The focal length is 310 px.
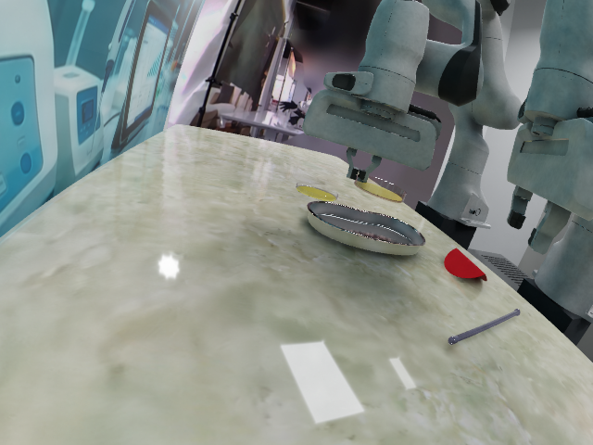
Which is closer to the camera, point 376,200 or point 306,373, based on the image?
point 306,373

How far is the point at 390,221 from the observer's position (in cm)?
52.1

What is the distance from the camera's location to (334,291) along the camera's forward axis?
294 mm

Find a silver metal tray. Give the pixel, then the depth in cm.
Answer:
(387, 235), 48.9 cm

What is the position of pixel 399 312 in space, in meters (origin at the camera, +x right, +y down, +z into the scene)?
(0.102, 0.089, 0.284)

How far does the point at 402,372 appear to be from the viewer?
20.6 centimetres

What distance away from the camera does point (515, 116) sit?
61.2cm

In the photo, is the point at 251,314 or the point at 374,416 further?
the point at 251,314

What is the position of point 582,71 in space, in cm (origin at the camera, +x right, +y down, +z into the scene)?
(25.6, -13.5, 16.7)

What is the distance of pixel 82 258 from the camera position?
8.92 inches

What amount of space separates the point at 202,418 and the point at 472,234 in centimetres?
87.2

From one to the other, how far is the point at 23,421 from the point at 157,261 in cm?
18.4

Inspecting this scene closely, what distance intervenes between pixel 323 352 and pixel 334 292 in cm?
8.8

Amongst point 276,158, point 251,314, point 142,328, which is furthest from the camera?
point 276,158

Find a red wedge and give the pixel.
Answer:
(454, 264)

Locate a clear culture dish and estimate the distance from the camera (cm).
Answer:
(381, 193), 42.8 cm

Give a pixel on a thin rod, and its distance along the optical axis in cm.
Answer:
(476,330), 26.5 cm

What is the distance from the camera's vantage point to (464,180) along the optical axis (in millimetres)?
749

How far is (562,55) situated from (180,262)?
0.413 m

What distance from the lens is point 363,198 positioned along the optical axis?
691 mm

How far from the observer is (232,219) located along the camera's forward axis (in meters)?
0.394
